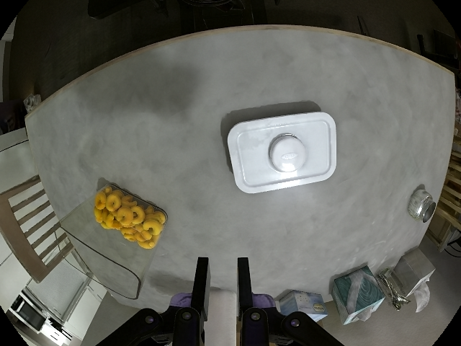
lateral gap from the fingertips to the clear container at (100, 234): Left by 6.9 in.
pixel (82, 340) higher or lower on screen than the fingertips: Lower.
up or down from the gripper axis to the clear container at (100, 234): Down.
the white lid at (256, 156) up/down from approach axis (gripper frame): Up by 1.3 in.
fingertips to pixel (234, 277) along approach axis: 7.8 in.
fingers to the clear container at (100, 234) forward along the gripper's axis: 2.9 in.
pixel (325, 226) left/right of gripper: Right.
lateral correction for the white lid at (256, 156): Right.
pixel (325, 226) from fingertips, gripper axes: Right by 8.0 in, then down by 4.8 in, then forward by 7.5 in.
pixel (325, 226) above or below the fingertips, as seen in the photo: Above.
